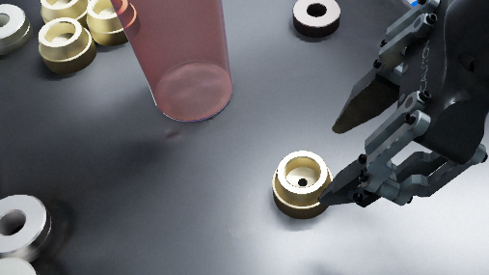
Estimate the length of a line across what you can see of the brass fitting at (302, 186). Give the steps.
Physical size ≈ 4.4 cm
Endpoints: (302, 150), (302, 218)
Apparent size = 218 - 150 = 68 px
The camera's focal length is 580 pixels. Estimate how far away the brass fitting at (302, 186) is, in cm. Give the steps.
Depth = focal length × physical size / apparent size = 580 × 4.4 / 68 = 37.5 cm
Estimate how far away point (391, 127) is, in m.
0.269
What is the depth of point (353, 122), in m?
0.367
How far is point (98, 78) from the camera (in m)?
0.457
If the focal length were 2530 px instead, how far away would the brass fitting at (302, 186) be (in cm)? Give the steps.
Depth = focal length × physical size / apparent size = 2530 × 4.4 / 68 = 163.7 cm
